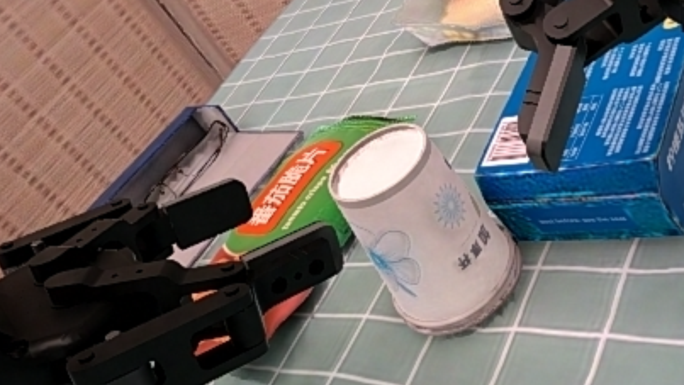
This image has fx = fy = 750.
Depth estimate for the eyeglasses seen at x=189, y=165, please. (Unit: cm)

From where the picture was taken, the eyeglasses seen at x=189, y=165 are about 66.5 cm away.

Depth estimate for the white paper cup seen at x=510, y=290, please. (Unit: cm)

From where the picture was taken, the white paper cup seen at x=510, y=290 is about 36.6 cm away.

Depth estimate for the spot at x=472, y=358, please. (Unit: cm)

From where the picture was taken, the spot at x=472, y=358 is about 35.4 cm away.

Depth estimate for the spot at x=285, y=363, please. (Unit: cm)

From where the picture was taken, the spot at x=285, y=363 is about 42.8 cm away.

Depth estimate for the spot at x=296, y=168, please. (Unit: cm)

From where the picture was taken, the spot at x=296, y=168 is about 52.3 cm away.

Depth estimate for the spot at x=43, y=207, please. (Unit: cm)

From where the picture was taken, the spot at x=43, y=207 is about 96.8 cm away.

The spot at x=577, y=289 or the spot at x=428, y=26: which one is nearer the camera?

Between the spot at x=577, y=289 and the spot at x=428, y=26, the one closer to the camera is the spot at x=577, y=289.

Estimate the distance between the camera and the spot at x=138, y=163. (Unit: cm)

The spot at x=138, y=163 is at a depth of 66.9 cm.

